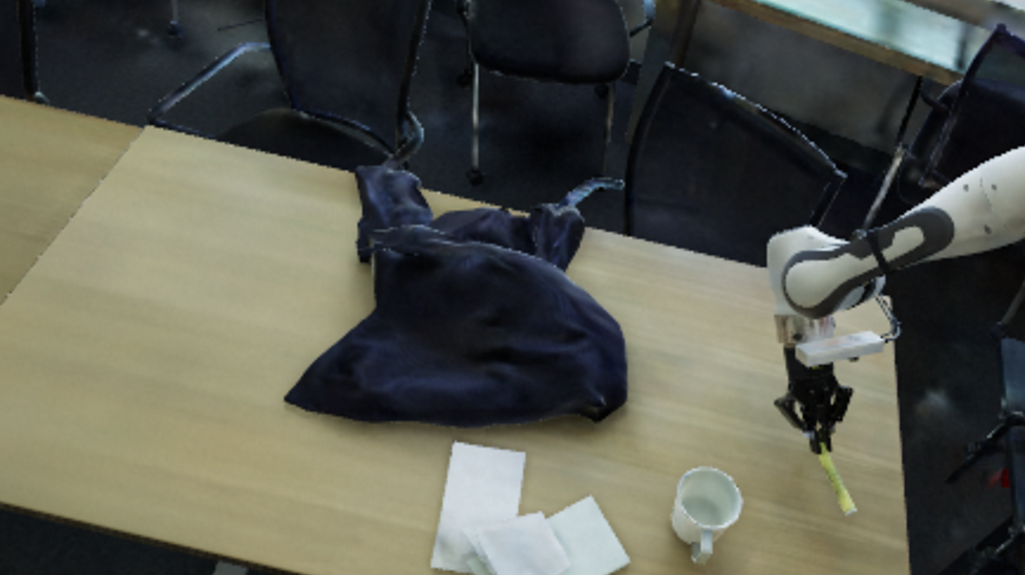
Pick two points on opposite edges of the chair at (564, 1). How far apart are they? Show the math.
Physical size: about 56.5 cm
Opposite edges: (456, 1), (653, 1)
Apparent size = 653 - 456 = 197 px
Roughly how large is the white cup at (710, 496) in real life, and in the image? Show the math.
Physical size: about 11.3 cm
Opposite edges: (681, 537), (726, 474)
Apparent size = sqrt((726 - 681)^2 + (537 - 474)^2) = 77 px
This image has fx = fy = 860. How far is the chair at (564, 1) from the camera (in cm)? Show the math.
Distance from the camera = focal length * physical size / apparent size = 860 * 56.5 / 197 = 246.6 cm
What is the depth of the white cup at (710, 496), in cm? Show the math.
Distance from the camera = focal length * physical size / apparent size = 860 * 11.3 / 77 = 126.2 cm
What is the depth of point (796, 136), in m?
1.655
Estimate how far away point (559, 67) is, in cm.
243.1
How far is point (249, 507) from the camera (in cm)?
122.8
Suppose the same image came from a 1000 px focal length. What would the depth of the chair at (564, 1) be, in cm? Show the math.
Distance from the camera = focal length * physical size / apparent size = 1000 * 56.5 / 197 = 286.8 cm
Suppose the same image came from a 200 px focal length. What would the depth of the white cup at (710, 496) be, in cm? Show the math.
Distance from the camera = focal length * physical size / apparent size = 200 * 11.3 / 77 = 29.4 cm
